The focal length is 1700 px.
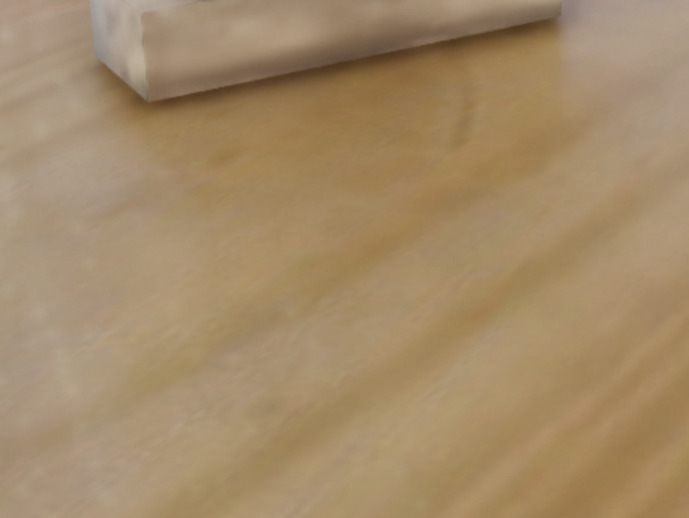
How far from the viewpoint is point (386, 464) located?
0.171 m

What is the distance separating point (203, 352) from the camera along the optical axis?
0.192m

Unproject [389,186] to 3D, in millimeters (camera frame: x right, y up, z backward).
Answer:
(6, 10, -230)

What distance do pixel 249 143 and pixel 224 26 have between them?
0.080ft

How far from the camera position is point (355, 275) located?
0.208 m

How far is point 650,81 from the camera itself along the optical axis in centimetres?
26.2

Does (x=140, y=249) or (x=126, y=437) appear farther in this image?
(x=140, y=249)

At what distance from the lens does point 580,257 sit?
0.690ft

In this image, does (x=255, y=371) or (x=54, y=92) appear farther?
(x=54, y=92)

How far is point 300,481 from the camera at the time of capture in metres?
0.169

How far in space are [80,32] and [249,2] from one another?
0.145ft

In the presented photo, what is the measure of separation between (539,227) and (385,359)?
0.126ft

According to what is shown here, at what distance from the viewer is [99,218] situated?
0.224 m

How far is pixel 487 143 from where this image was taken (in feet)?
0.797

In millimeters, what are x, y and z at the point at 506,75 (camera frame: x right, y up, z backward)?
(25, 29, -266)

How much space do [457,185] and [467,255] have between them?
0.021 metres

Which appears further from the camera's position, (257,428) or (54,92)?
(54,92)

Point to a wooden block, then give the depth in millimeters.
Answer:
[368,20], 271 millimeters
